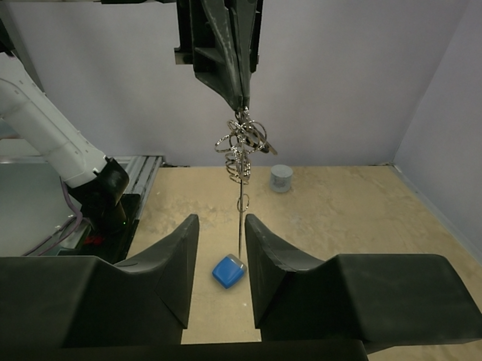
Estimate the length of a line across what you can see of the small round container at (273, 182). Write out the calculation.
Actual size ≈ 5.5 cm
Endpoints: (269, 182), (290, 185)
Size in pixels = √((290 - 269)² + (185 - 182)²) = 21 px
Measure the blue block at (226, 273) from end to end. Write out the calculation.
Actual size ≈ 5.4 cm
Endpoints: (218, 282), (240, 260)
Size in pixels = √((240 - 218)² + (282 - 260)²) = 31 px
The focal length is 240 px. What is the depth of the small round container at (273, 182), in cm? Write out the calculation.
Distance = focal length · actual size / size in pixels = 240 · 5.5 / 21 = 62.9 cm
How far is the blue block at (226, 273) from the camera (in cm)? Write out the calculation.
Distance = focal length · actual size / size in pixels = 240 · 5.4 / 31 = 41.8 cm
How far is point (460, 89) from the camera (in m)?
0.573
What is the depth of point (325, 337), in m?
0.045
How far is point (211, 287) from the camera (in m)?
0.430
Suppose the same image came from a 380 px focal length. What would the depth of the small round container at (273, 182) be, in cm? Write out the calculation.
Distance = focal length · actual size / size in pixels = 380 · 5.5 / 21 = 99.5 cm
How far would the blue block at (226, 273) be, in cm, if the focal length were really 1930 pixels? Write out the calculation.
Distance = focal length · actual size / size in pixels = 1930 · 5.4 / 31 = 336.2 cm
